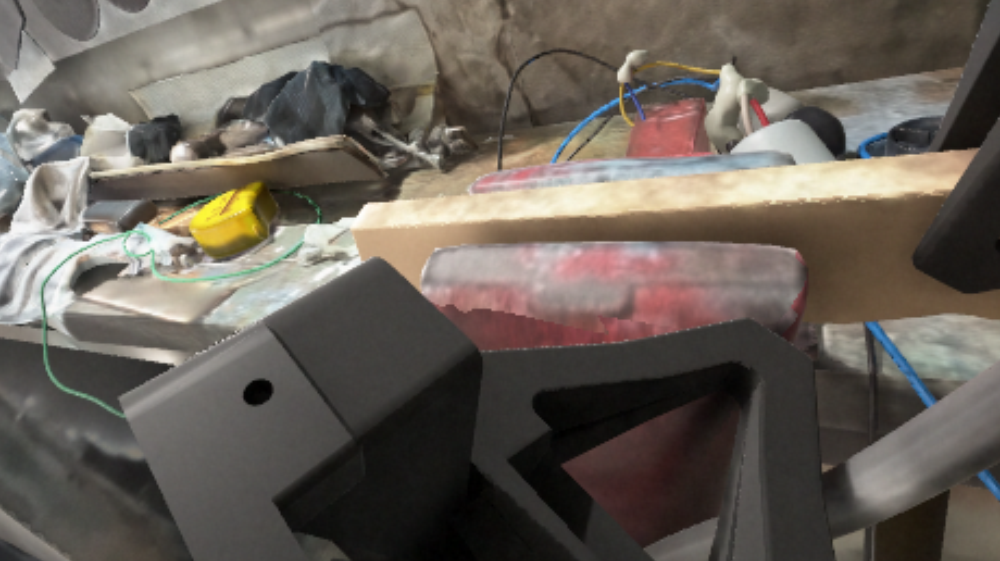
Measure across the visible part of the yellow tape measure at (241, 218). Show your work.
True size ≈ 8.0 cm
Edge pixels: (197, 241), (275, 202)
Size in pixels = √((275 - 197)² + (241 - 202)²) = 87 px
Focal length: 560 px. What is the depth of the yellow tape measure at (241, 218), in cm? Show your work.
Distance from the camera = focal length · true size / size in pixels = 560 · 8.0 / 87 = 51.5 cm
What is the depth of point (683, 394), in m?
0.106
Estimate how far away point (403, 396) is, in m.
0.049
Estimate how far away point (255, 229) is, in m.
0.503
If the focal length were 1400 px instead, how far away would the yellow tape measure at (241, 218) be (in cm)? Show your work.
Distance from the camera = focal length · true size / size in pixels = 1400 · 8.0 / 87 = 128.7 cm
